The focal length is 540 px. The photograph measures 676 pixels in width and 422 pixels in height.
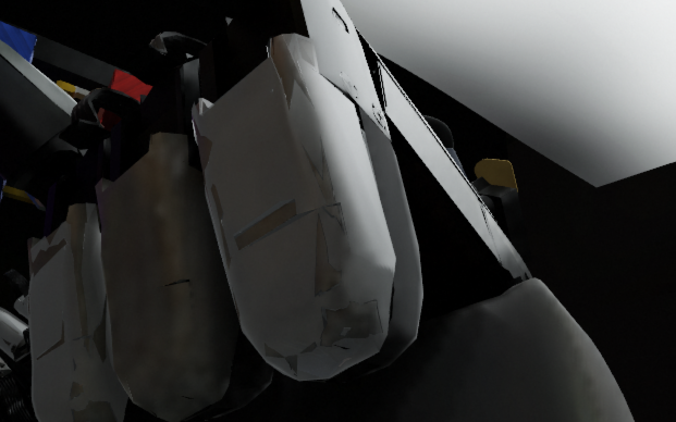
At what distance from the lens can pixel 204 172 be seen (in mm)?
54

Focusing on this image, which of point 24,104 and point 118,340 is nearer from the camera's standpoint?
point 118,340

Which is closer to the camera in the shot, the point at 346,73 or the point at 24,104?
the point at 346,73

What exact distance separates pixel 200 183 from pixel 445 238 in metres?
0.036

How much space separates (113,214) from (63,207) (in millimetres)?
30

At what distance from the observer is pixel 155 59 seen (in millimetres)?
80

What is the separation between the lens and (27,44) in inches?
6.12

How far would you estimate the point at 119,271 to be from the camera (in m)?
0.058

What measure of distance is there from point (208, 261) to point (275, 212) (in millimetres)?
14

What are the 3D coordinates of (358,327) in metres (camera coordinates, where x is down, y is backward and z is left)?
(0.009, -0.041, -0.001)

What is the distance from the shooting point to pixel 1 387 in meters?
0.205

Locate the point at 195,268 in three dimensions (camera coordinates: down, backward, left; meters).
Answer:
(0.006, -0.055, 0.015)

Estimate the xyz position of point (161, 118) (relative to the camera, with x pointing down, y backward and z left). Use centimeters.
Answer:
(-1.3, -7.6, 2.5)

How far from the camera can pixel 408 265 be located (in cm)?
5.0

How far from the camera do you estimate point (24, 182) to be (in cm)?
10.9

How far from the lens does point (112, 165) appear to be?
0.241 ft

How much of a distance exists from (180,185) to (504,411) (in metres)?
0.045

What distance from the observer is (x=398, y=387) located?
0.072 metres

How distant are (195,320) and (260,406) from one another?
0.044 meters
